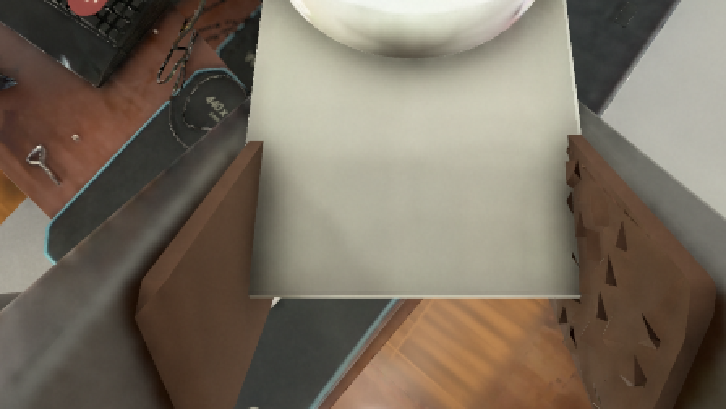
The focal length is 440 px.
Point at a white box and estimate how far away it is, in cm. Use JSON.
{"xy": [474, 171], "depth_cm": 5.9}
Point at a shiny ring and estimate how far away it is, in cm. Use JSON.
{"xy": [384, 25], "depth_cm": 5.5}
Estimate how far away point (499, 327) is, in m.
1.228
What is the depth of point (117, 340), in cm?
3.4
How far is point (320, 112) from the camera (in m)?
0.062
